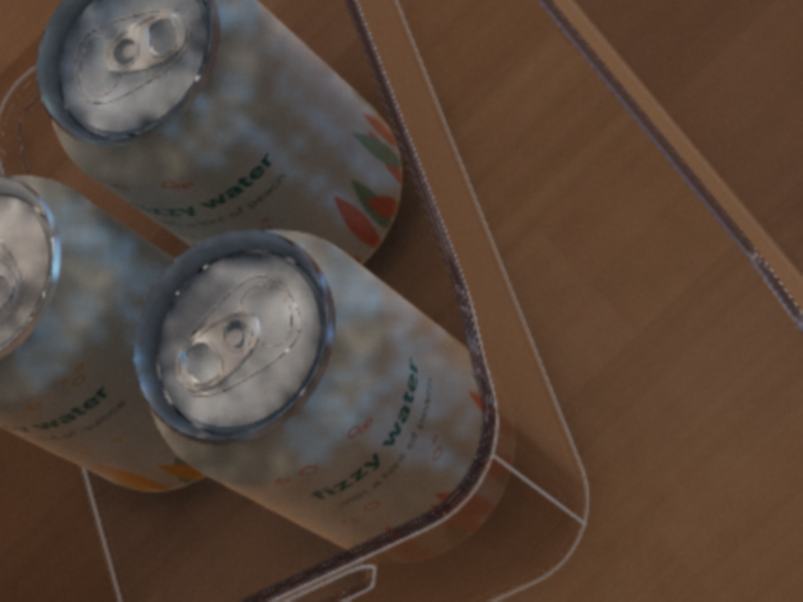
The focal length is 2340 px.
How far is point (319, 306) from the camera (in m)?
0.567
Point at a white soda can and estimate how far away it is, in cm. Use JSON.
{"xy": [157, 107], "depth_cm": 60.9}
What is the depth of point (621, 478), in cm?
64.5
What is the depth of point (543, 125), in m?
0.695
